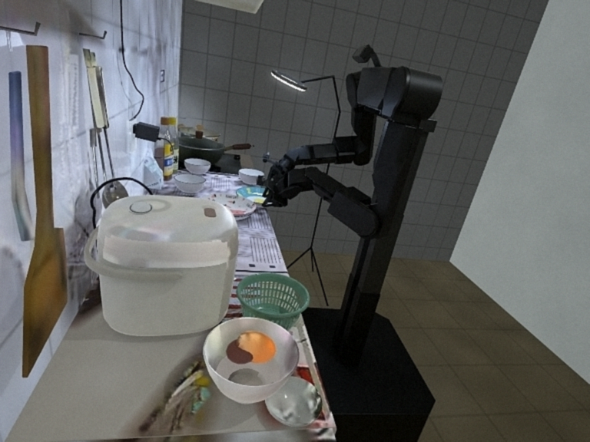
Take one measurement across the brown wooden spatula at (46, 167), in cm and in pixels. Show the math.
Physical size: about 35.1 cm
Edge pixels: (44, 344), (48, 51)
Size in the image = sqrt((48 - 44)^2 + (344 - 51)^2) = 293 px
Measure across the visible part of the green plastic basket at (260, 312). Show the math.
Physical size: about 14.5 cm
Edge pixels: (236, 287), (305, 309)
Size in the image = sqrt((305 - 236)^2 + (309 - 287)^2) = 72 px
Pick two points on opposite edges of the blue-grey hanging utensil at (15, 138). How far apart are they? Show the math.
Physical size: about 19.0 cm
Edge pixels: (10, 72), (25, 240)
Size in the image = sqrt((25 - 10)^2 + (240 - 72)^2) = 169 px
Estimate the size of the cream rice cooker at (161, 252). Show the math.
Physical size: about 26.9 cm
Edge pixels: (161, 195), (161, 335)
Size in the image = 335 - 195 = 140 px
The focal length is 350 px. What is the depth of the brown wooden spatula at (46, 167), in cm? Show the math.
Depth = focal length * physical size / size in the image = 350 * 35.1 / 293 = 41.9 cm
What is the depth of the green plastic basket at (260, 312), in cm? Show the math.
Depth = focal length * physical size / size in the image = 350 * 14.5 / 72 = 70.5 cm
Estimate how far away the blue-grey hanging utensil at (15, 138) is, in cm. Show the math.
Depth = focal length * physical size / size in the image = 350 * 19.0 / 169 = 39.3 cm
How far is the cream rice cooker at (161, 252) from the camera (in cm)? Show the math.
Depth = focal length * physical size / size in the image = 350 * 26.9 / 140 = 67.2 cm
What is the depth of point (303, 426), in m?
0.55
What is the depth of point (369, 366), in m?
1.47
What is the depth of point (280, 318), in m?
0.67
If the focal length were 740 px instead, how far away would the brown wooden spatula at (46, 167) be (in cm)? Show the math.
Depth = focal length * physical size / size in the image = 740 * 35.1 / 293 = 88.6 cm
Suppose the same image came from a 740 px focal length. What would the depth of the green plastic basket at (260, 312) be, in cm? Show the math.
Depth = focal length * physical size / size in the image = 740 * 14.5 / 72 = 149.0 cm
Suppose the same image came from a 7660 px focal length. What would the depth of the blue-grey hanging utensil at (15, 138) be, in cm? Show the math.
Depth = focal length * physical size / size in the image = 7660 * 19.0 / 169 = 861.2 cm
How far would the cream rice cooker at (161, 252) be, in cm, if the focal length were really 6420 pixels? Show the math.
Depth = focal length * physical size / size in the image = 6420 * 26.9 / 140 = 1233.6 cm
